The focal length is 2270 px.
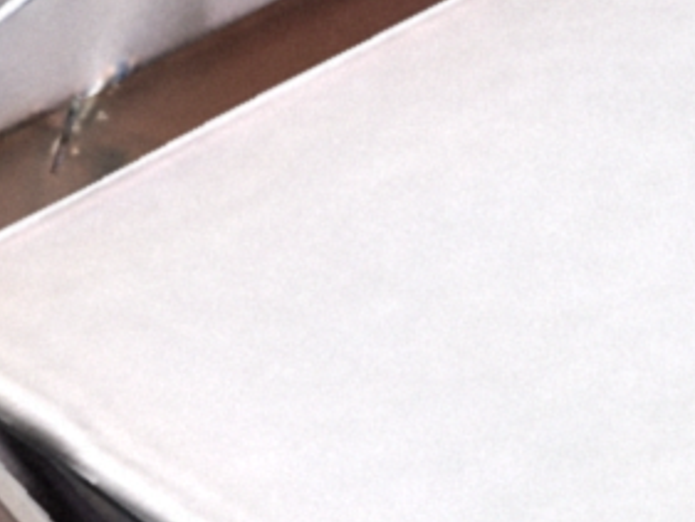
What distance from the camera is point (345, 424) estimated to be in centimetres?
26.5

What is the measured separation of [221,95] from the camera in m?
0.42

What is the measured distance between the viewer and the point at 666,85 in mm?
318

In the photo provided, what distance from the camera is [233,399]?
0.27 m

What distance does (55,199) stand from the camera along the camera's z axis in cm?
39.9

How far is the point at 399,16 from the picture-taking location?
17.12 inches

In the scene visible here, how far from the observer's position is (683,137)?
307 millimetres

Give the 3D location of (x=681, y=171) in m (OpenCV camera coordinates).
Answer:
(0.044, -0.012, 0.301)

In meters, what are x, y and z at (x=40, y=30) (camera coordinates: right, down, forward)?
(-0.054, -0.041, 0.402)

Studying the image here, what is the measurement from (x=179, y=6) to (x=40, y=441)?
0.547ft

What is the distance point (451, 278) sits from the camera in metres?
0.29

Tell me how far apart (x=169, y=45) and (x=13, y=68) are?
0.04 metres

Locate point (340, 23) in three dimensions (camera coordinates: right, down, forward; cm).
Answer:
(-0.1, -4.5, 43.4)

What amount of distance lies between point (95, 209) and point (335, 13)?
0.432 ft

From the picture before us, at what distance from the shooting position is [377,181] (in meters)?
0.31
